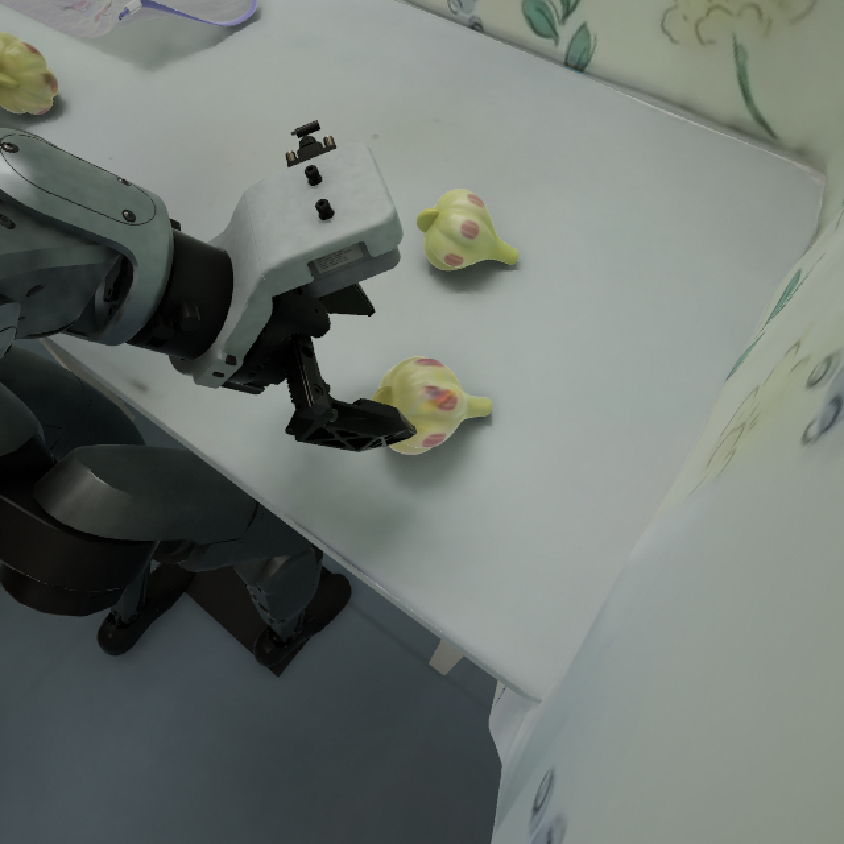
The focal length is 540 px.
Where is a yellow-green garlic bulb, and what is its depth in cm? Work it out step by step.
Location: (464, 226)
Opposite edges: (431, 262), (491, 220)
Size in pixels = sqrt((491 - 431)^2 + (262 - 220)^2) = 73 px
True size: about 5.5 cm
Distance = focal length * true size / size in pixels = 540 * 5.5 / 73 = 40.7 cm
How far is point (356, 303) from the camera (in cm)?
32.2
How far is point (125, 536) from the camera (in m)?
0.388
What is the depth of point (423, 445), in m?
0.316
